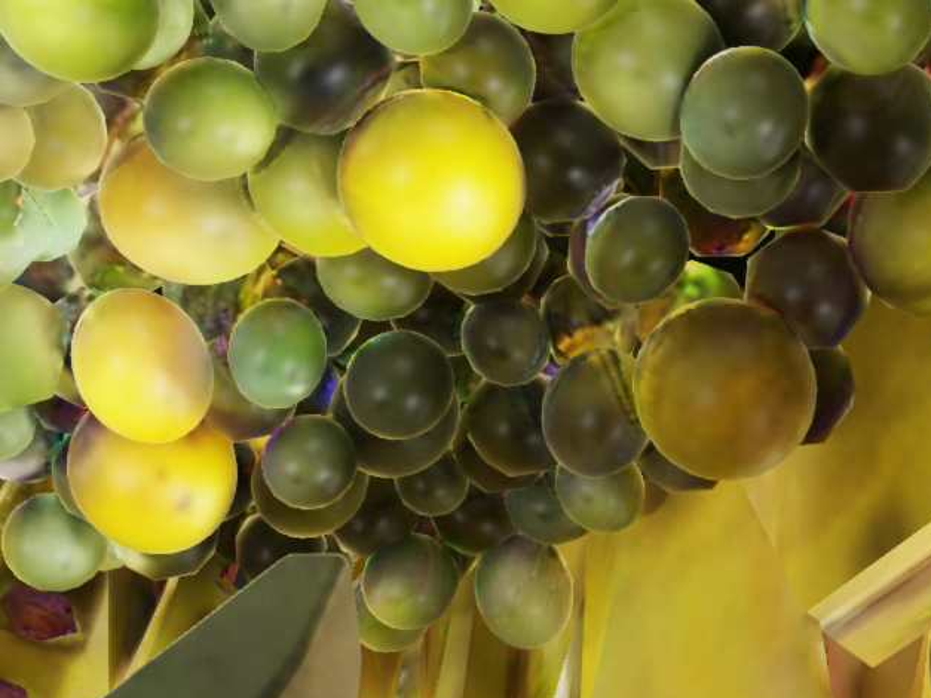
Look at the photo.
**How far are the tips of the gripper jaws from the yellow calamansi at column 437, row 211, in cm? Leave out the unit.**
10.4

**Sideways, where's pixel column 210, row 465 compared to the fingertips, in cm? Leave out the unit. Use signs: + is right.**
-6.8

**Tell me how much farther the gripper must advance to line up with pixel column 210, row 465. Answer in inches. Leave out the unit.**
4.5

